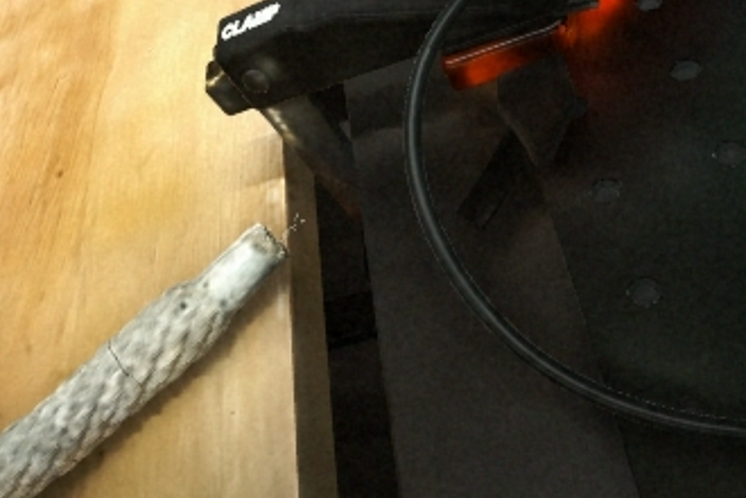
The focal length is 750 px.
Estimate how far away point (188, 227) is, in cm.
23.1
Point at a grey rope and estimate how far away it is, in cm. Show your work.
Position in the image: (186, 331)
Edge pixels: (7, 427), (49, 483)
Size in pixels = √((49 − 7)² + (483 − 427)²) = 70 px
Actual size ≈ 1.8 cm
Distance from the camera = focal length × actual size / size in pixels = 750 × 1.8 / 70 = 19.3 cm
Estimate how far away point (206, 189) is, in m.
0.237
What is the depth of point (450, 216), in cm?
18.5
